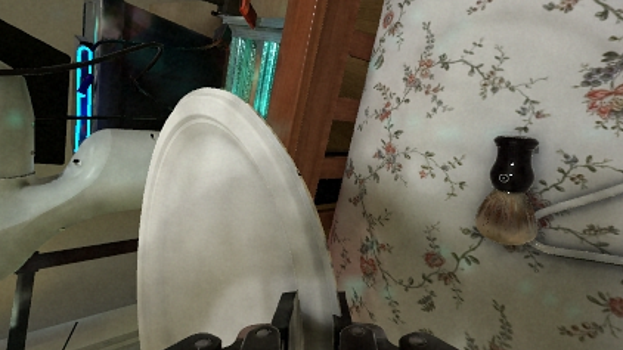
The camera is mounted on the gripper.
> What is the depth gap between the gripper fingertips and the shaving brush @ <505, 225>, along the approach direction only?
Approximately 0.144 meters
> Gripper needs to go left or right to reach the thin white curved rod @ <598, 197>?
Right
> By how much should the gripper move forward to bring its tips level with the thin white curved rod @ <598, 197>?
Approximately 0.117 meters
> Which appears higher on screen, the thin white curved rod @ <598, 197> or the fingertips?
The thin white curved rod @ <598, 197>
